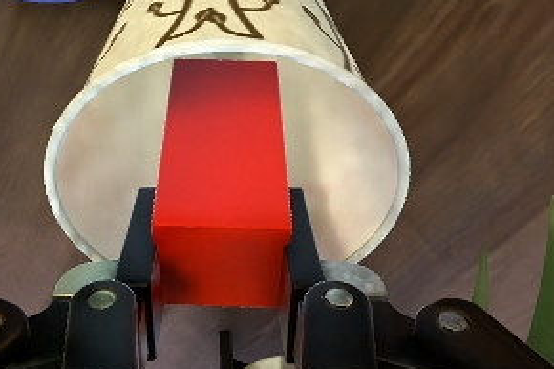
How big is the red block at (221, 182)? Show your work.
True span ≈ 6.4 cm
Opposite edges: (219, 305), (225, 59)
Apparent span = √((225 − 219)² + (305 − 59)²) = 246 px
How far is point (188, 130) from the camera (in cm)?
14.4
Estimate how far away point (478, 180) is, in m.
0.307
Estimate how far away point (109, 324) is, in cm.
10.2
